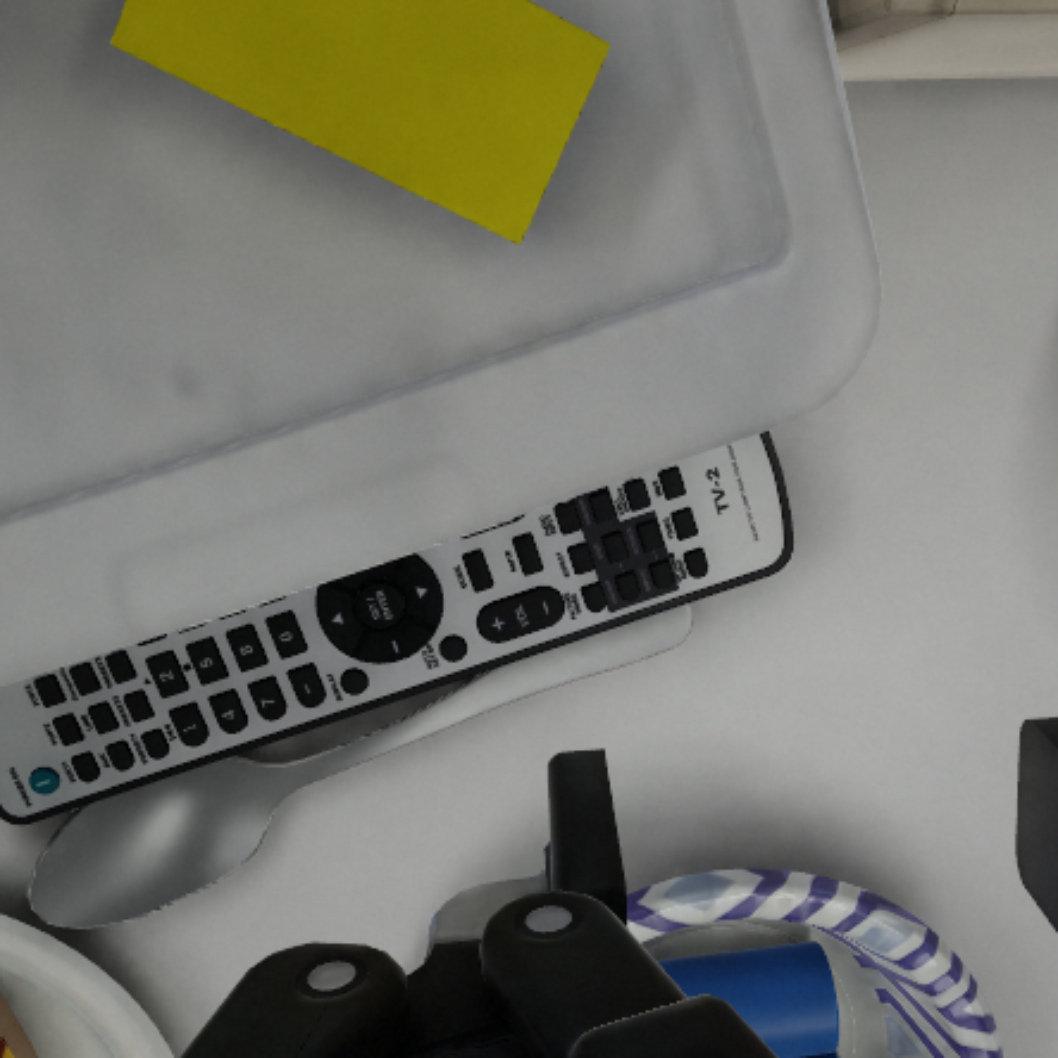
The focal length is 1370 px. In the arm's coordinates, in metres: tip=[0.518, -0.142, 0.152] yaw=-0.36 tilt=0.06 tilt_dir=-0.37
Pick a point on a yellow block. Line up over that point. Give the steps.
Yellow block: pixel (358, 63)
Spot straight below the gripper: (630, 498)
Offset right in the picture ≈ -0.048 m
Offset up in the picture ≈ 0.091 m
Picture right, in the arm's axes = (cos(yaw), sin(yaw)) = (cos(-0.36), sin(-0.36)) = (0.936, -0.352)
Picture up, in the arm's axes = (-sin(yaw), cos(yaw)) = (0.352, 0.936)
Move = offset right * picture right + offset up * picture up = -0.048 * (0.936, -0.352) + 0.091 * (0.352, 0.936) = (-0.013, 0.102) m
Target = tip + move = (0.518, -0.142) + (-0.013, 0.102) = (0.505, -0.040) m
Length of the move = sqrt((-0.013)^2 + 0.102^2) = 0.103 m
Lined up before the move (within 0.02 m)? 0.103 >= 0.02, so no
